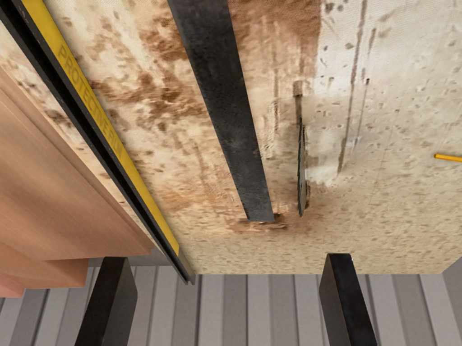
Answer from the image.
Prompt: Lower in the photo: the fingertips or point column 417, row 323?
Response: Point column 417, row 323 is lower in the photo.

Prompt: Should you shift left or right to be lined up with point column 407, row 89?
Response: Right, as far as I can tell.

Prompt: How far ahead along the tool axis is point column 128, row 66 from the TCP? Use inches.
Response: Roughly 12.4 in ahead of the tips.

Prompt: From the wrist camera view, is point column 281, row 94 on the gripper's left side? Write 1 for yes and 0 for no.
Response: 0

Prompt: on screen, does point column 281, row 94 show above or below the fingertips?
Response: Point column 281, row 94 appears above the fingertips in the 2D image.

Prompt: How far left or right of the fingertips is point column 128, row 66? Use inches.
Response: Best guess: 4.3 in left.

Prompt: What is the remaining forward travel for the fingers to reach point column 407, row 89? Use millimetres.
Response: 314 mm ahead.

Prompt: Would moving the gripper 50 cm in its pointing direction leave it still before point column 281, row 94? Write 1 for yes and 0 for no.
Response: 0

